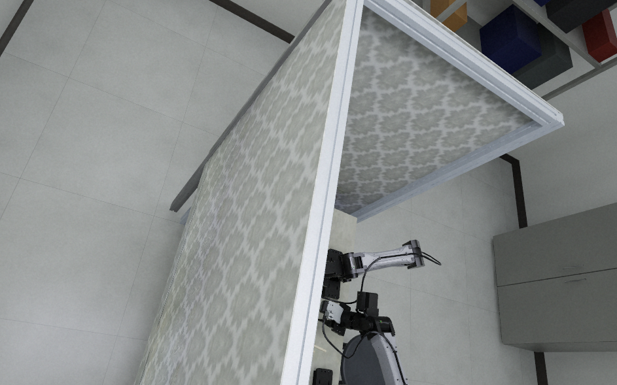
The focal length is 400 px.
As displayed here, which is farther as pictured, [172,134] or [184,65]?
[184,65]

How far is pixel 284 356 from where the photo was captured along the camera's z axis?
49.7 cm

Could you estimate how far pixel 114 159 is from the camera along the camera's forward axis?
2.085 m

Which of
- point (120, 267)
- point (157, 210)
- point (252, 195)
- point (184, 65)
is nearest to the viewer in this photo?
point (252, 195)

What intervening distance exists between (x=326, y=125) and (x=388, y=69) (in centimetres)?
54.7

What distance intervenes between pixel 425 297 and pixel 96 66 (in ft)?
8.426

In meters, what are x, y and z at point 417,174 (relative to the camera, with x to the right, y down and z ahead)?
(0.424, -0.071, 1.550)

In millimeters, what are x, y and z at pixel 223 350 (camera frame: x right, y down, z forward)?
(-147, 274, 689)

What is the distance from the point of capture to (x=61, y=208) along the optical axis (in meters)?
1.887

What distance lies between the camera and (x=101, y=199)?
1.988 m

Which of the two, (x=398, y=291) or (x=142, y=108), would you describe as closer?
(x=142, y=108)

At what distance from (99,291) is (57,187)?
53.8cm

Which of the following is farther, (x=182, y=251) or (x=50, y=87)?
(x=50, y=87)

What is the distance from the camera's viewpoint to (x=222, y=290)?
32.35 inches

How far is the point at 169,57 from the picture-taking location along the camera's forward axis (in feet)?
8.049

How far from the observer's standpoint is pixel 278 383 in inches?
19.15

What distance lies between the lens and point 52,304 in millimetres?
1746

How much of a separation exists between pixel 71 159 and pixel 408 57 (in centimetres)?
171.0

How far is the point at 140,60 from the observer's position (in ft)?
7.700

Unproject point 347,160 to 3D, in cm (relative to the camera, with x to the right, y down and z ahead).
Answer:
(15.2, -12.4, 154.0)

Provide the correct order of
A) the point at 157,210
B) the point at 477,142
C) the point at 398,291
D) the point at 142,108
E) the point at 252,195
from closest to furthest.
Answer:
the point at 252,195
the point at 477,142
the point at 157,210
the point at 142,108
the point at 398,291

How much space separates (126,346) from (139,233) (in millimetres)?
540

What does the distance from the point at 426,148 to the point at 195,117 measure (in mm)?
1513
